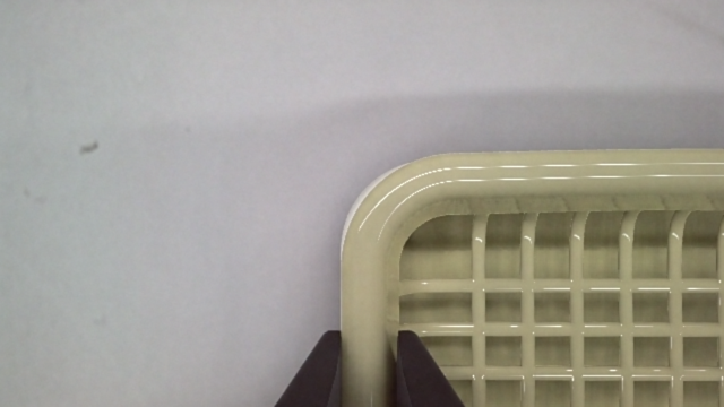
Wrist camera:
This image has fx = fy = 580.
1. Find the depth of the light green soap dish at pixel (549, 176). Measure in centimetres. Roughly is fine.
10 cm
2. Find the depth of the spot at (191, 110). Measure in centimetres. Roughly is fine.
14 cm
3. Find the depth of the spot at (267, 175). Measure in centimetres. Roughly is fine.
14 cm
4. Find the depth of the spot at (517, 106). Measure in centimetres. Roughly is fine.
13 cm
